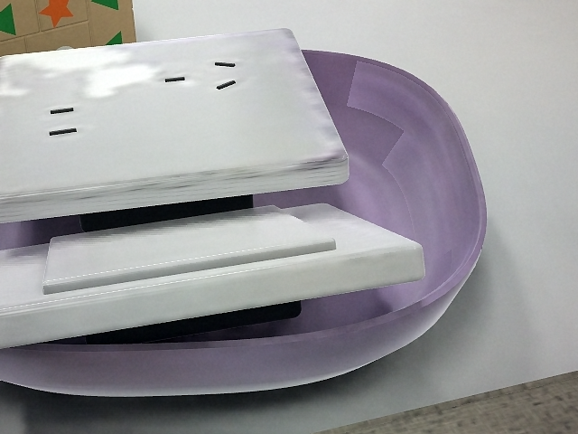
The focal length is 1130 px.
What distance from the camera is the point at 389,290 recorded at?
0.27 metres

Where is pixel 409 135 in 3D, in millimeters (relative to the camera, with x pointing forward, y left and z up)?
(318, -34, 23)

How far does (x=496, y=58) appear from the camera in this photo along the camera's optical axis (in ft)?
1.30

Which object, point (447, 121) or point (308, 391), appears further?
point (447, 121)

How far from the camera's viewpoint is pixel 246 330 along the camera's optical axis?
0.854ft

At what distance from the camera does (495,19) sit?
42.5cm

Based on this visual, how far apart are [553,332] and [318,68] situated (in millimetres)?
116

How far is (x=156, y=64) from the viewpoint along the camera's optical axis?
1.026ft

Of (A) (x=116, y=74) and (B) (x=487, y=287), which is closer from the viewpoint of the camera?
(B) (x=487, y=287)

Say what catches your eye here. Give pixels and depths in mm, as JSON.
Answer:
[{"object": "white switch panel", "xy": [195, 278], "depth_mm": 205}]

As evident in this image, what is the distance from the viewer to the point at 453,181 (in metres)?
0.28

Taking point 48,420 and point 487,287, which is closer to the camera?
point 48,420

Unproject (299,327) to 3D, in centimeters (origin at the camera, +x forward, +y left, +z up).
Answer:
(26.1, -0.2, -2.6)

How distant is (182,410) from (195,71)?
0.341 feet

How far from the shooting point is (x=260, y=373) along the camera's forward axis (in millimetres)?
227

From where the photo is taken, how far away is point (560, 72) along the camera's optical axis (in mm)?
383
